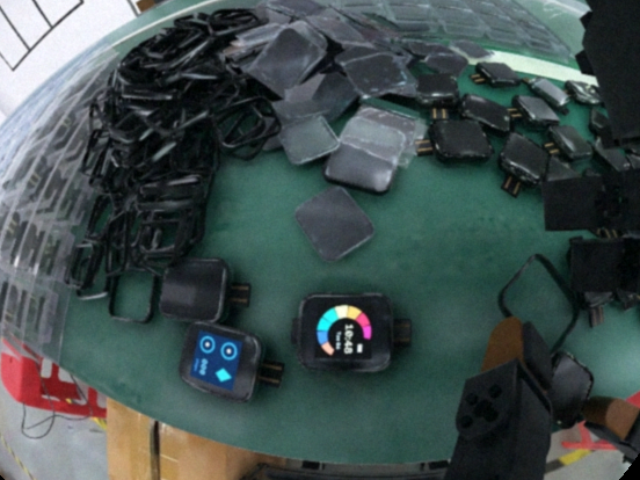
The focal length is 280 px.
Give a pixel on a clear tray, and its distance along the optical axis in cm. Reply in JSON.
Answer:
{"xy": [27, 202], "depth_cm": 12.1}

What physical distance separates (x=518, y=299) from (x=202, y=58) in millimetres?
278

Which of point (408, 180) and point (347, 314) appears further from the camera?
point (408, 180)

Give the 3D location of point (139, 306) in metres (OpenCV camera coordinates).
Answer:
(-0.118, 0.046, 0.151)

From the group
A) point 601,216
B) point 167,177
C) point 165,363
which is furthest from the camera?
point 167,177

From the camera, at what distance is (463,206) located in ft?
0.483

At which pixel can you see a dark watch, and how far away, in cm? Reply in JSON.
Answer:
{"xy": [204, 282], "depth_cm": 13.7}

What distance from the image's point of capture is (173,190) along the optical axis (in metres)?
0.143

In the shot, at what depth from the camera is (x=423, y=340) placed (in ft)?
0.402

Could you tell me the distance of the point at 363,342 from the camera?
0.114m

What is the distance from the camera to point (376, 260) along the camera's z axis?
143 millimetres

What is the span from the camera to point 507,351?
0.249ft

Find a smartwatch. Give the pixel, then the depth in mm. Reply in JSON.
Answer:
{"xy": [357, 333], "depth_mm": 116}

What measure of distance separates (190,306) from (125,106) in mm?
171

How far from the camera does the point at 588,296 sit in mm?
101

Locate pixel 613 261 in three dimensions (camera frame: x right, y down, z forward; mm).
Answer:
(130, 12, 71)

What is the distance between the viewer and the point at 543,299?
11.7 centimetres

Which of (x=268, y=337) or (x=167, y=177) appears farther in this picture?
(x=167, y=177)

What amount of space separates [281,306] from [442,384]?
91 mm

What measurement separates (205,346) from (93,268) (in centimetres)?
11.5
